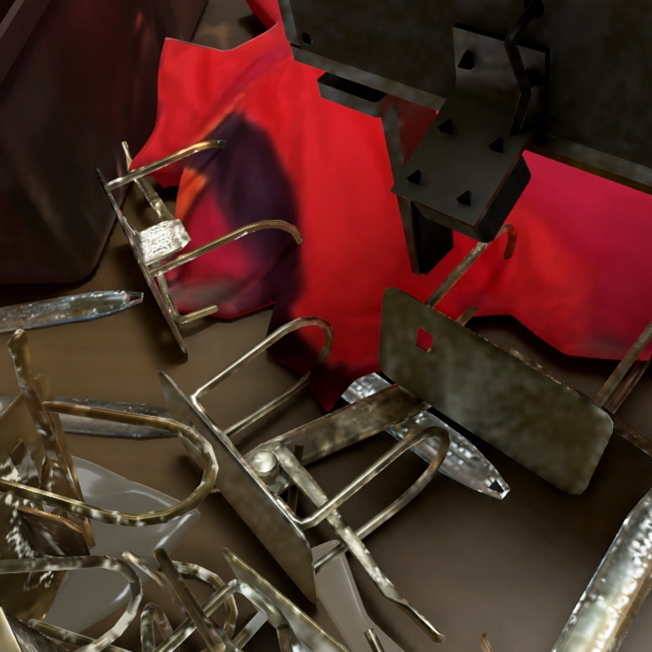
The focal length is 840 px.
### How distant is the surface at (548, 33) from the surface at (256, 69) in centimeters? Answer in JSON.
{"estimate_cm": 28.4}

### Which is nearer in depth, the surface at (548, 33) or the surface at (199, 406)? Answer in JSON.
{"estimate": "surface at (548, 33)"}

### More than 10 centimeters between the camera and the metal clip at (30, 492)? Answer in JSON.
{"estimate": true}

